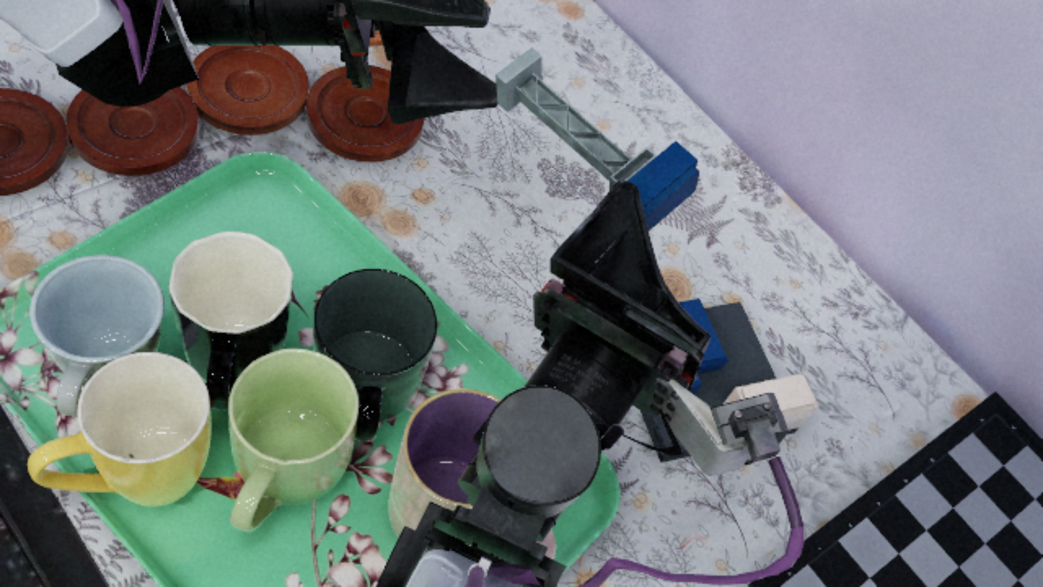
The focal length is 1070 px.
Input: Quick check: the light green cup at pixel column 276, row 437 wider than 0.05 metres?
a: No b: Yes
Output: b: Yes
Input: Seen from the camera, which is farther off, the blue building block at pixel column 659, row 185 or the light green cup at pixel column 276, row 437?
a: the light green cup b: the blue building block
Output: a: the light green cup
Input: Does the yellow cup at pixel column 157, row 444 or the grey toy lattice tower sit farther from the camera?
a: the yellow cup b: the grey toy lattice tower
Output: a: the yellow cup
Input: Let me know the depth of the light blue cup at pixel column 96, row 330.
a: 0.486 metres b: 0.800 metres c: 0.295 metres
Output: b: 0.800 metres
